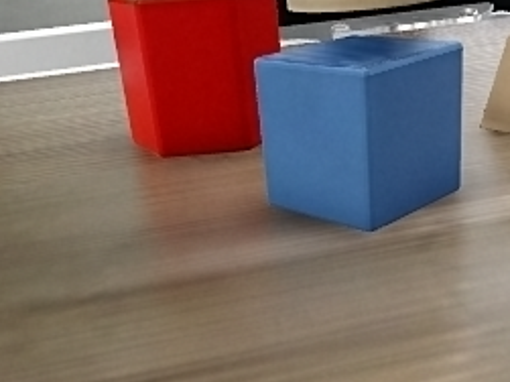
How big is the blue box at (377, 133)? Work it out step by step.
Physical size ≈ 3.9 cm
Edge pixels: (260, 133), (460, 133)
Size in pixels = 460 - 260 = 200 px
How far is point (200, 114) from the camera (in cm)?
19.0
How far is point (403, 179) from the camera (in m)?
0.141
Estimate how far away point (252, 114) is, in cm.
19.4
